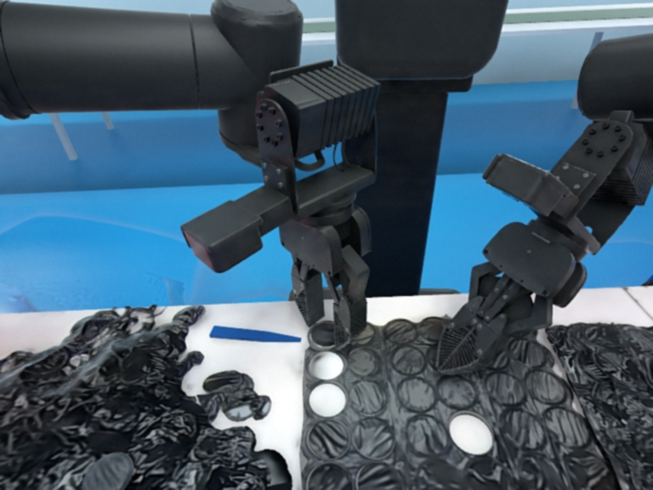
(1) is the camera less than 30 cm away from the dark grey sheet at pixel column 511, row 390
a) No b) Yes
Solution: a)
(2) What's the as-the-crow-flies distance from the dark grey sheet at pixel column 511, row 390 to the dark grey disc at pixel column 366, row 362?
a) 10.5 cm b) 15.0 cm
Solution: b)
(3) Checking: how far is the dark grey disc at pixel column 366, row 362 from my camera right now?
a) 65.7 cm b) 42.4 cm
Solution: b)
